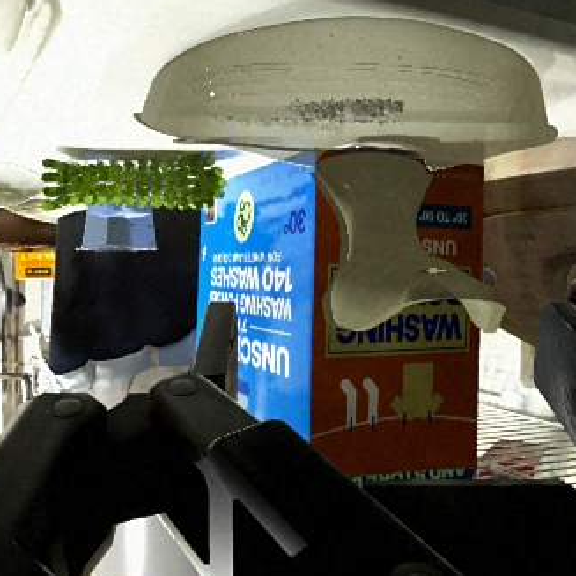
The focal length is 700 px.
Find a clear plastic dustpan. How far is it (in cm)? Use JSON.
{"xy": [400, 85], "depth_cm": 23.7}
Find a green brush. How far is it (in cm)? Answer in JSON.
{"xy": [180, 180], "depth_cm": 54.5}
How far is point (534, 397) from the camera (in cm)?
108.6
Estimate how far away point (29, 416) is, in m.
0.11
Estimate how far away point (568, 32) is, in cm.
27.1
